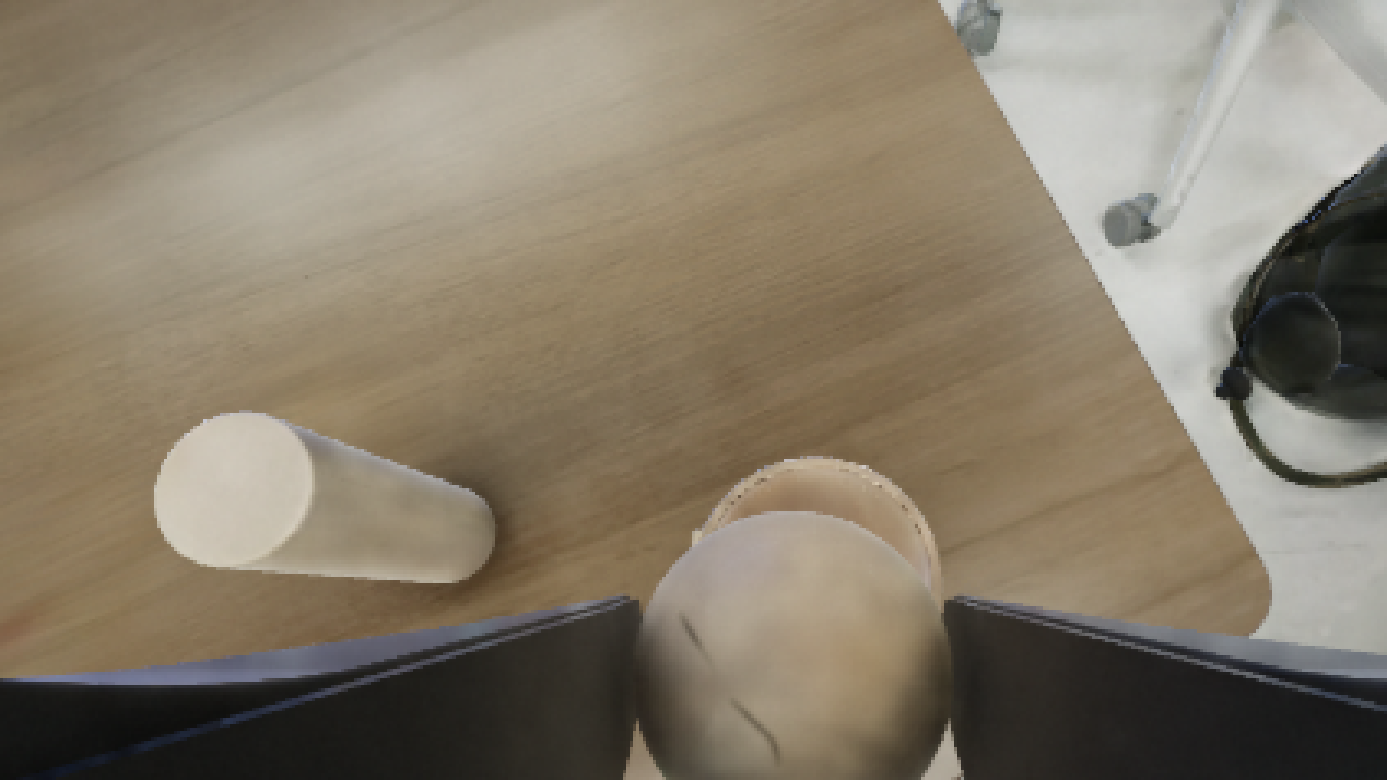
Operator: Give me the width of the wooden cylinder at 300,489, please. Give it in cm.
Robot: About 2.8 centimetres.
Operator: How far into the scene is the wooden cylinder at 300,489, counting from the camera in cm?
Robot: About 13.6 centimetres.
